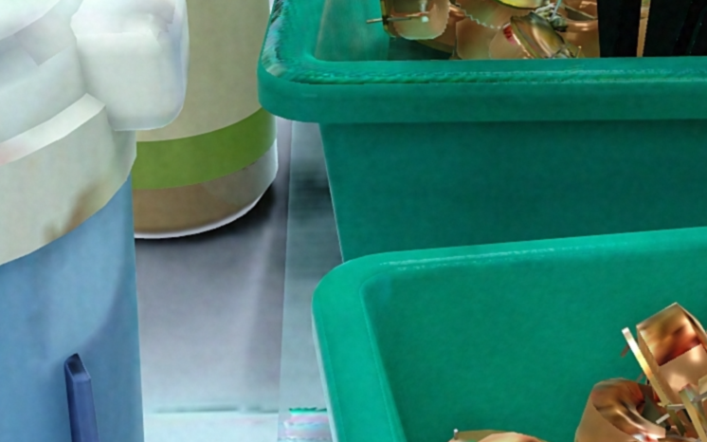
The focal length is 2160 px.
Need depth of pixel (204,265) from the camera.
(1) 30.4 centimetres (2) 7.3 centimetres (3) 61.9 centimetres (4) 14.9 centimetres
3
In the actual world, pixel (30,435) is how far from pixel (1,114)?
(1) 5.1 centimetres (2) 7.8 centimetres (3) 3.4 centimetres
1
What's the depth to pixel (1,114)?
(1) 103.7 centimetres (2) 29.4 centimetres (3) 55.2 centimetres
2
